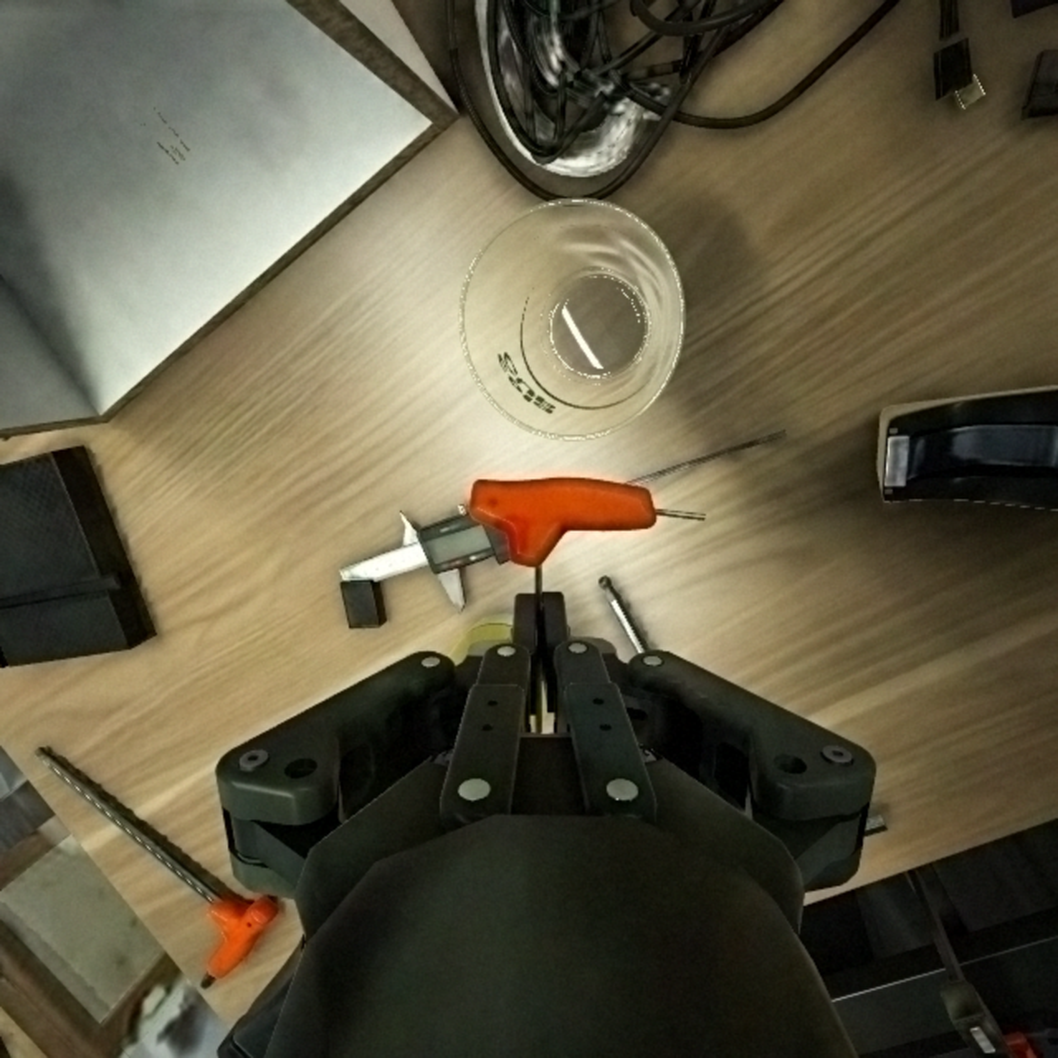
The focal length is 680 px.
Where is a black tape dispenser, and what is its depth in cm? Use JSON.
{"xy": [934, 443], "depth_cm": 30.8}
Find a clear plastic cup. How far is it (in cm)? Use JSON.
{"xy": [551, 308], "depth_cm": 38.2}
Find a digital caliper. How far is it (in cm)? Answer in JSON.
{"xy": [465, 541], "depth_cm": 41.7}
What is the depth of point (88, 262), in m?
0.424
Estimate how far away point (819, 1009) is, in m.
0.074
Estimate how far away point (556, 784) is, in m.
0.128
